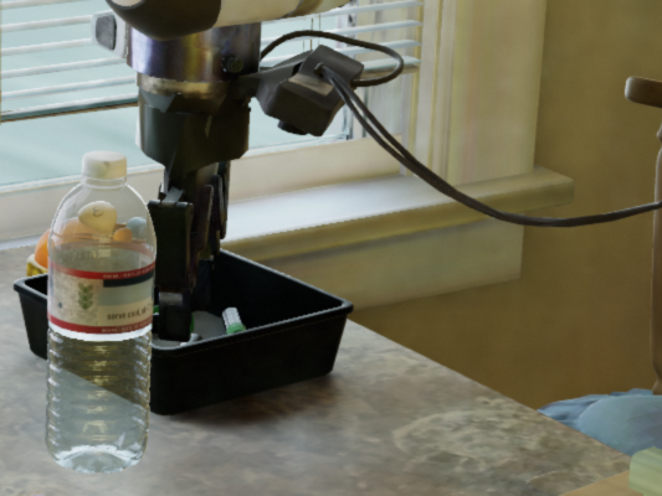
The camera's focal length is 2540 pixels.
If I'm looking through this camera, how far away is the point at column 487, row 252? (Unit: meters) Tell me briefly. Roughly 2.37 m from the viewpoint.
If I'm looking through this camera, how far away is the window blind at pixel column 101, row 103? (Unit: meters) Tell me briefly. Roughly 2.08 m from the viewpoint.
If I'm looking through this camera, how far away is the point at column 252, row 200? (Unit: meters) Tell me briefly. Roughly 2.25 m from the viewpoint.
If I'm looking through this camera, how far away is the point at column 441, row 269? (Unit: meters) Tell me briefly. Roughly 2.35 m from the viewpoint.
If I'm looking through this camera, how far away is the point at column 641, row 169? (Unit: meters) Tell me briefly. Roughly 2.49 m from the viewpoint.
